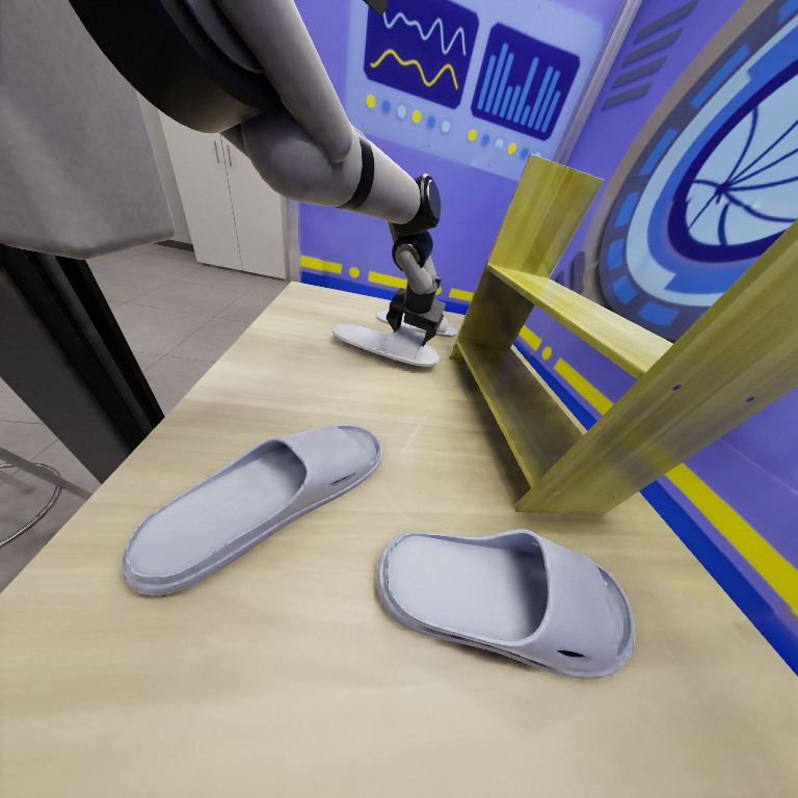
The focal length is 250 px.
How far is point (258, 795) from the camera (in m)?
0.16
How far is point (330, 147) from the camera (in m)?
0.19
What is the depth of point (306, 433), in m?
0.32
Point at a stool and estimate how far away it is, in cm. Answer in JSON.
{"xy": [46, 476], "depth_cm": 71.8}
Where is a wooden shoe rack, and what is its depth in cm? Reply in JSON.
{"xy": [726, 383], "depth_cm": 22.0}
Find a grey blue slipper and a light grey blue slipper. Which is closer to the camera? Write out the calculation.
Grey blue slipper: at (452, 581), depth ≈ 25.8 cm
Light grey blue slipper: at (411, 351), depth ≈ 55.0 cm
Comparison: 25.8 < 55.0
Closer to the camera: grey blue slipper
